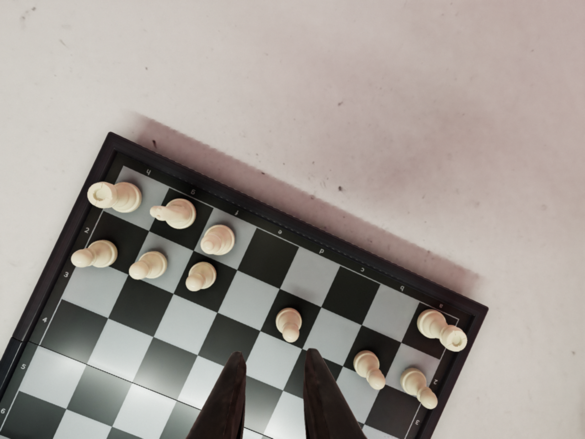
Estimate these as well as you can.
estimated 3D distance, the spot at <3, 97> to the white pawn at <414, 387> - 30.0 cm.
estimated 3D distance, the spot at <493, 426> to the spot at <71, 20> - 38.6 cm.
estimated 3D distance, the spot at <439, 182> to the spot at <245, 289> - 14.6 cm.
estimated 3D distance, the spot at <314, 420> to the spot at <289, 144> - 15.8 cm.
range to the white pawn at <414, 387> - 17.1 cm.
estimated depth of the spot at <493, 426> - 20.8 cm.
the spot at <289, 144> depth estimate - 19.3 cm.
